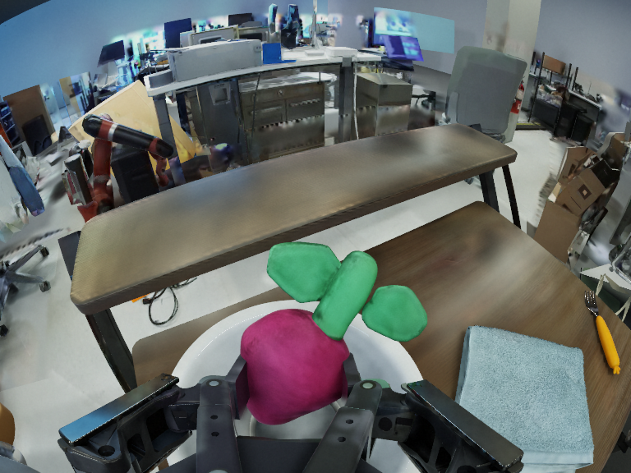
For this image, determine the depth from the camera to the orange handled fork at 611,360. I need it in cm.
23.0 centimetres

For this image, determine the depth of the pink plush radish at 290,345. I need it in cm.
13.1 centimetres

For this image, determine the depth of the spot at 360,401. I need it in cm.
9.6 centimetres

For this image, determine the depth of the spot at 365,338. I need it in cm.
24.6 centimetres

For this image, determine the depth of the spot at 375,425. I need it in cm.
10.0 centimetres

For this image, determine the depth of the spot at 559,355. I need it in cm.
24.3 centimetres

